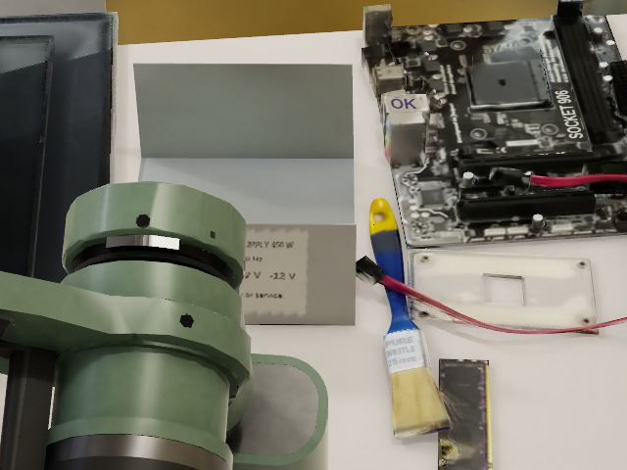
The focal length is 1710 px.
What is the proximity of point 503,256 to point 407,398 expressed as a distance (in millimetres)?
141

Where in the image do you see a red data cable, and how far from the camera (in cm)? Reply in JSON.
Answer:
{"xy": [366, 265], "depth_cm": 103.6}

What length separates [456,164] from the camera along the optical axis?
1.127m

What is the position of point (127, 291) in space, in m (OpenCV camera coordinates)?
(-0.053, 0.016, 0.490)

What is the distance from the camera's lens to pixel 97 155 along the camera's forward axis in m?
1.138

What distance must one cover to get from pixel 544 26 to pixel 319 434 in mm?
655

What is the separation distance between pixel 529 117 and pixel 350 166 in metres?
0.131

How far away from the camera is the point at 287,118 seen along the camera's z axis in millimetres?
1113

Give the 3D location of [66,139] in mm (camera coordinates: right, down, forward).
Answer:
(-166, -64, 1149)

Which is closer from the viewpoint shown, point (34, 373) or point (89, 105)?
point (34, 373)

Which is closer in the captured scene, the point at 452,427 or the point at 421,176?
the point at 452,427

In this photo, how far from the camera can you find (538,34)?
1.229 m

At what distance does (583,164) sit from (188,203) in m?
0.642

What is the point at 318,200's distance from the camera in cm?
110.5

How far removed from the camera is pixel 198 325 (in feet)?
1.599

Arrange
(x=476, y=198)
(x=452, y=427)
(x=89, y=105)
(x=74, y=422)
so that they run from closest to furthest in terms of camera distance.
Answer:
(x=74, y=422) < (x=452, y=427) < (x=476, y=198) < (x=89, y=105)

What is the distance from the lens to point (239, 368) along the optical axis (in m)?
0.501

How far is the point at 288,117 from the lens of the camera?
111.2 centimetres
